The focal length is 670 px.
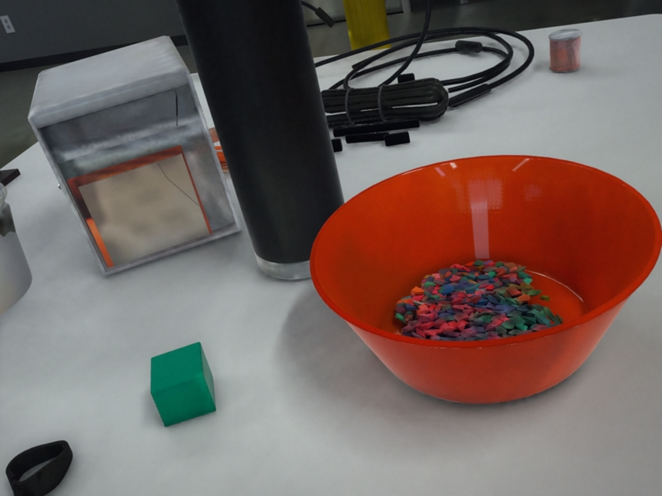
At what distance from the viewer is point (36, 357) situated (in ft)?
1.473

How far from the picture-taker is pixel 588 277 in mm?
379

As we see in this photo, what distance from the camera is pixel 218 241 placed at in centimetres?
53.3

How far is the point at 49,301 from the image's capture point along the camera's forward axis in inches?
19.98

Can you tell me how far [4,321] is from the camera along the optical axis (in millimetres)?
497

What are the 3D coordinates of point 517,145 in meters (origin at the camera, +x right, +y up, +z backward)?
(0.159, 0.087, -0.568)

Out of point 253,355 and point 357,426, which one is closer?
point 357,426

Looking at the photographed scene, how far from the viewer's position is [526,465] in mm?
300

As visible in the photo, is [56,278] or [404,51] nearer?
[56,278]

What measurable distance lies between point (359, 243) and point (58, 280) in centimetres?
27.0

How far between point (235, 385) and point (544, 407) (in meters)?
0.170

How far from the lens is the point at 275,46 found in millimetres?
380

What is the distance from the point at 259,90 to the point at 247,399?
17.7 centimetres

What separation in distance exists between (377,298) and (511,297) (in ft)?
0.258

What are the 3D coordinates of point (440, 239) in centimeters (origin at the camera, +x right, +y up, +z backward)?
(7.1, 0.5, -42.8)

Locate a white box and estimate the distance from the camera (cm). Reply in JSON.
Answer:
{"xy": [145, 96], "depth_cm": 46.8}

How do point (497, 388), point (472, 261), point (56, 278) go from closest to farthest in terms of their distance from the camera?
point (497, 388)
point (472, 261)
point (56, 278)

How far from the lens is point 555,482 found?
0.951 feet

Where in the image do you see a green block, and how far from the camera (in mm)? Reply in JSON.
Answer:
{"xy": [185, 369], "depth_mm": 362}
